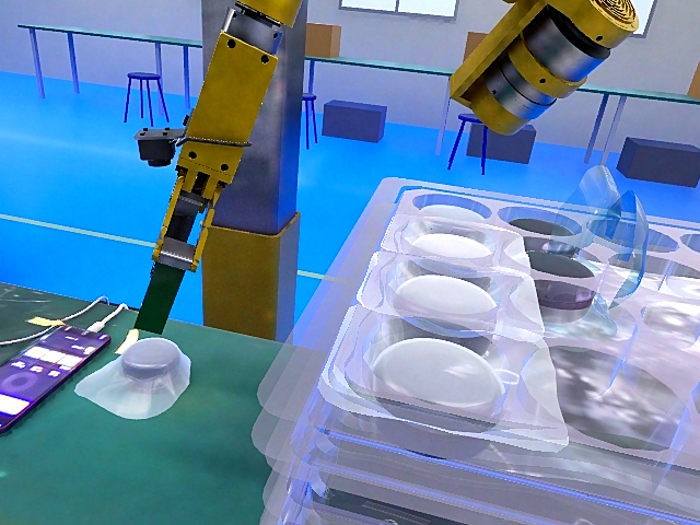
Q: Please report the distance between the lens and the spot at pixel <172, 324>. [cm]
A: 61.0 cm
Q: Give the depth of the phone seen at <54, 358> relative to the camera. [cm]
A: 51.9 cm
Q: Depth of the wrapped round puck seen at <135, 391> from the viewer? [cm]
A: 47.7 cm
Q: Is the spot at pixel <39, 516> located more distant from the camera compared to the spot at pixel <459, 101>? Reply YES or NO.
A: NO
Q: how far between the phone seen at <54, 358> and the wrapped round puck seen at <135, 391>
[cm]
A: 11.3 cm
Q: Please tell me the depth of the spot at pixel <141, 133> as seen from the camera. [cm]
A: 36.8 cm
Q: From this vantage point, how far off is the spot at pixel <187, 451>? [cm]
A: 43.9 cm
Q: please estimate depth for the spot at pixel <181, 132>
[cm]
A: 38.0 cm
